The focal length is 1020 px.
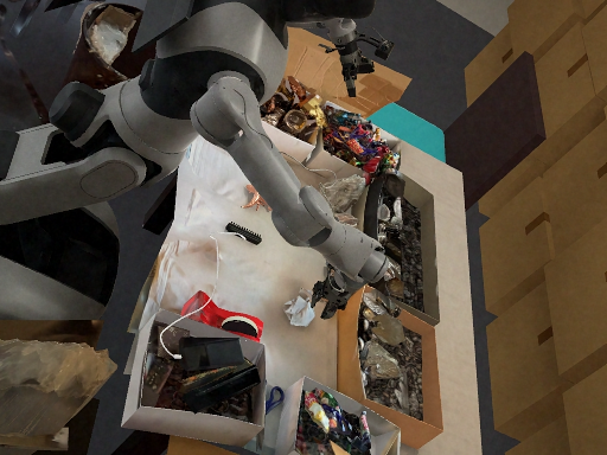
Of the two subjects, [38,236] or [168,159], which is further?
[38,236]

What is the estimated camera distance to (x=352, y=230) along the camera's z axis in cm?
234.6

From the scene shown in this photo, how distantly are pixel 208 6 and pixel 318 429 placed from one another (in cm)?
100.6

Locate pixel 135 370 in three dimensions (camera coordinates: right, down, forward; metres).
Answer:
(-0.371, 0.316, 2.247)

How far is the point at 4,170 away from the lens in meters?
2.662

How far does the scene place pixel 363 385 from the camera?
2.503m

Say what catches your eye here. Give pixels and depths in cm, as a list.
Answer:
- black rectangular block [195,350]: 228.5 cm
- crumpled white sheet [302,300]: 267.2 cm
- white box [174,425]: 221.4 cm
- long black box [198,399]: 219.6 cm

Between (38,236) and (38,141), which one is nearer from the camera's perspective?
(38,141)

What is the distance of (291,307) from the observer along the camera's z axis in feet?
8.701

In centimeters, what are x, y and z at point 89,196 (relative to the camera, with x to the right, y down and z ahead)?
(-55.5, -8.1, 263.3)

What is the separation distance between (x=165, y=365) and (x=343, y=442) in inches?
19.20

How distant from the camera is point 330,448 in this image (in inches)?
94.48

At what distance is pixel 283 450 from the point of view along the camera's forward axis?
2333mm

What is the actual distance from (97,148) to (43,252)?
1.846 ft

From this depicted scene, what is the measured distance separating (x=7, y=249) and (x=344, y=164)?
1005 mm

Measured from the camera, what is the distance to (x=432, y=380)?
2.697 metres

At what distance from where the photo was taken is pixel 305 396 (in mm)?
2396

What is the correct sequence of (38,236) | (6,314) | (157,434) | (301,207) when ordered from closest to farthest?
(301,207) → (157,434) → (6,314) → (38,236)
